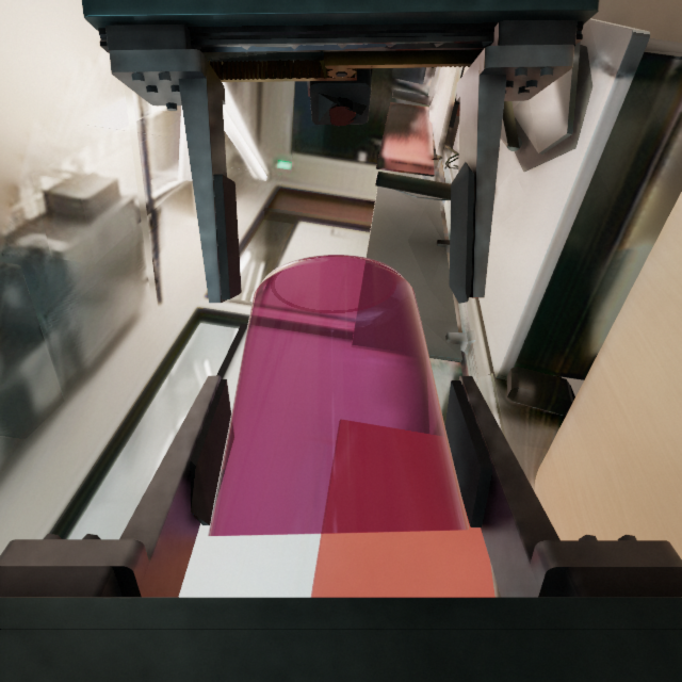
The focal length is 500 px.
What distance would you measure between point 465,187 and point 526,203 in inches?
45.99

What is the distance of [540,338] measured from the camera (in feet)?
4.001

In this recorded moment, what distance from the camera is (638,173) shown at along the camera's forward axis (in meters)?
0.986

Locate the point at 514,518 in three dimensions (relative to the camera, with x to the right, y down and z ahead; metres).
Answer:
(0.039, 0.040, 0.113)

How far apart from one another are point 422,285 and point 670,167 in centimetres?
83.2

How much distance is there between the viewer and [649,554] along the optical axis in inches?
3.82

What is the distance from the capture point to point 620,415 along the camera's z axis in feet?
2.280

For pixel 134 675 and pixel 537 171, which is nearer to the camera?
pixel 134 675

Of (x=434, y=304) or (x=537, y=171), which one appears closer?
(x=537, y=171)

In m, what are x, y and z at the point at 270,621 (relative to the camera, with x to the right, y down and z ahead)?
(-0.012, 0.046, 0.082)

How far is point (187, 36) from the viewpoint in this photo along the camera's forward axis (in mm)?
149

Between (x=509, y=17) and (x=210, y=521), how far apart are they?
172 mm

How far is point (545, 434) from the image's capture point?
1.130 metres

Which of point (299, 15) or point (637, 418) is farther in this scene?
point (637, 418)

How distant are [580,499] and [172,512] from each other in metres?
0.794

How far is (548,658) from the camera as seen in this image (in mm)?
77

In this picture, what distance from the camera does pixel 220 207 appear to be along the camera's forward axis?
0.541ft
